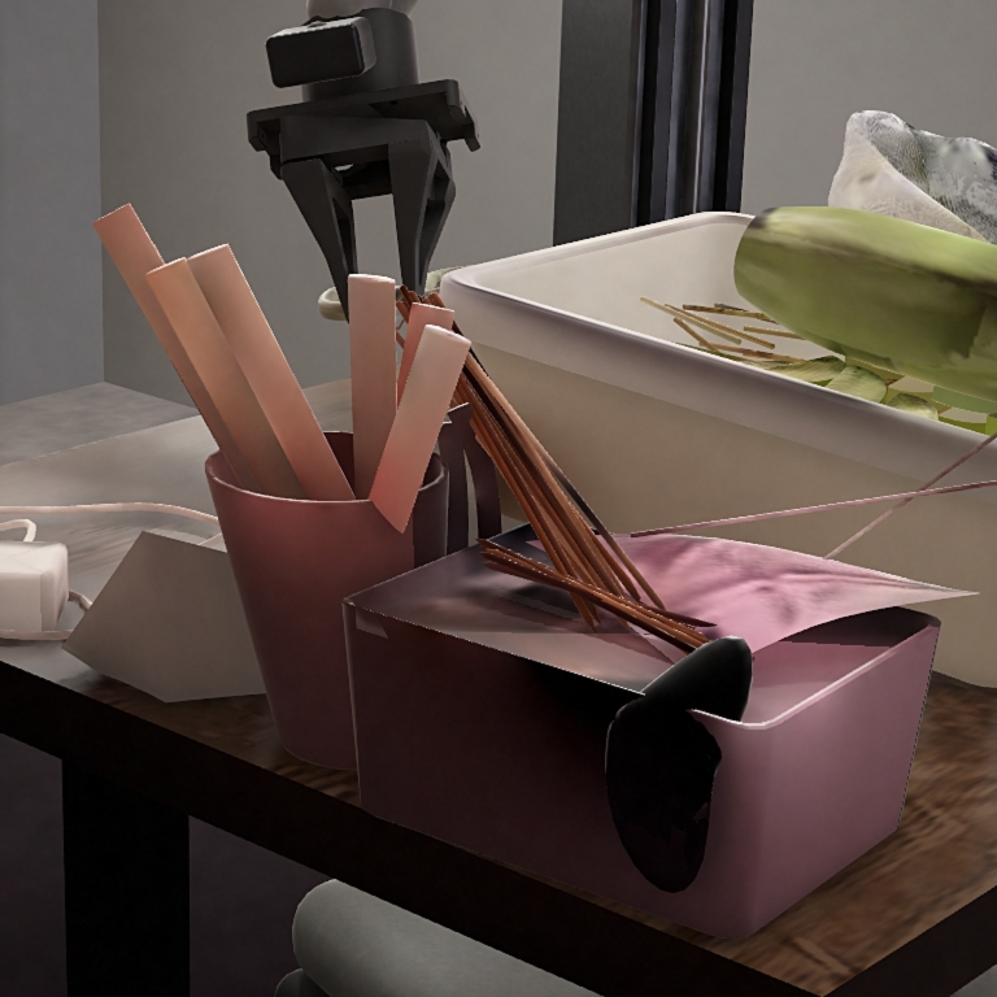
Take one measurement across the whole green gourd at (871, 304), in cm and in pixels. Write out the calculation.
Actual size: about 6.3 cm
Edges: (856, 360), (897, 218)
Size in pixels = sqrt((897 - 856)^2 + (360 - 218)^2) = 148 px
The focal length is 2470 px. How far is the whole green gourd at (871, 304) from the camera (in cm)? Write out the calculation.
Depth = focal length * actual size / size in pixels = 2470 * 6.3 / 148 = 105.1 cm
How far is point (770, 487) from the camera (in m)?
1.031
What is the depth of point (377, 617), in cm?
84.1
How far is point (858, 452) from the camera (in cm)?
98.2
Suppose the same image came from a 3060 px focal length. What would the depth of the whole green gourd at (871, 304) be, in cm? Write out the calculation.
Depth = focal length * actual size / size in pixels = 3060 * 6.3 / 148 = 130.3 cm
